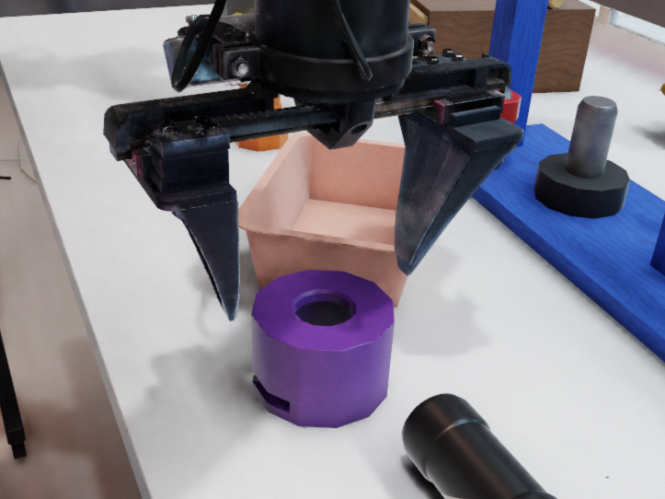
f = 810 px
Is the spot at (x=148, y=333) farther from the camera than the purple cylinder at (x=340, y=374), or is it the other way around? The spot at (x=148, y=333) is deeper.
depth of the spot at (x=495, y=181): I'd say 56.1 centimetres.
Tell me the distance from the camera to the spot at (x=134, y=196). 55.1 centimetres or so.
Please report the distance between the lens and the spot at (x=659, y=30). I'd estimate 98.7 centimetres.
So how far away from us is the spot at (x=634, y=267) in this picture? Maybe 46.8 centimetres.
